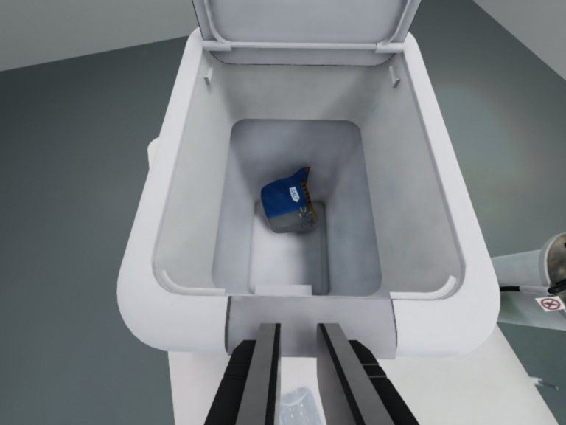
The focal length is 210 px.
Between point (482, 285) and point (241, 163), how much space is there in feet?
1.022

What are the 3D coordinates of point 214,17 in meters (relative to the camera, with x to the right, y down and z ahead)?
(-0.048, -0.137, 0.146)

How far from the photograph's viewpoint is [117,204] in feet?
4.250

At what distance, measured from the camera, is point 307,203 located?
37.9 cm

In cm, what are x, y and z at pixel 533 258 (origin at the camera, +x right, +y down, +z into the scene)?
(60.1, 11.0, 49.9)

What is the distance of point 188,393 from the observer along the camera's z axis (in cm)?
35.1

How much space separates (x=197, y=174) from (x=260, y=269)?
0.994ft

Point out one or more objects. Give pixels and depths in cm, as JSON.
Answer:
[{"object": "packet", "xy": [301, 216], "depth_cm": 39.0}]

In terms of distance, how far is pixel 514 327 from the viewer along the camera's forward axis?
105.0cm

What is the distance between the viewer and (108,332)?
3.416ft

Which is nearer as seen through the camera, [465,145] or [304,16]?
[304,16]

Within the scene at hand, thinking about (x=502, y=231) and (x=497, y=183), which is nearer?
(x=502, y=231)

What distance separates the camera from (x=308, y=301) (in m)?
0.094

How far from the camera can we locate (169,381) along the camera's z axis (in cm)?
96.8

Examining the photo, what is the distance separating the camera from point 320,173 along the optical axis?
1.255 feet

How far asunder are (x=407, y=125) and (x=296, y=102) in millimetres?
124

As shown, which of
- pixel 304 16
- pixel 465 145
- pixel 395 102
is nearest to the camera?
pixel 304 16

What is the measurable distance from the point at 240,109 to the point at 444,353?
261 mm
